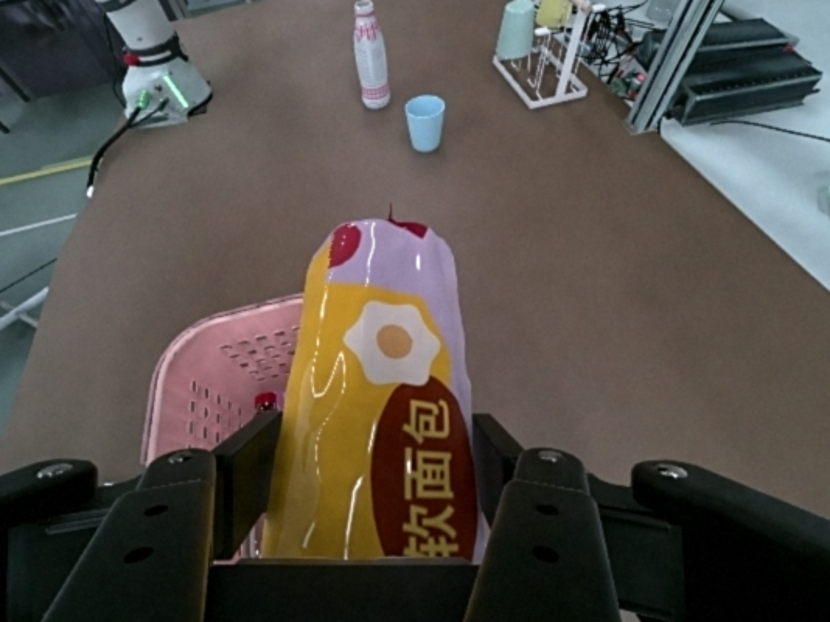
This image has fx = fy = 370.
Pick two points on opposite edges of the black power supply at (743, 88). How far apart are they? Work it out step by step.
Actual span: about 12.7 cm
Opposite edges: (737, 56), (749, 114)
Span in the image = sqrt((749 - 737)^2 + (114 - 56)^2) = 59 px
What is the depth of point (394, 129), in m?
0.828
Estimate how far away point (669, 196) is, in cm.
63.8
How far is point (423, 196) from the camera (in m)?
0.701
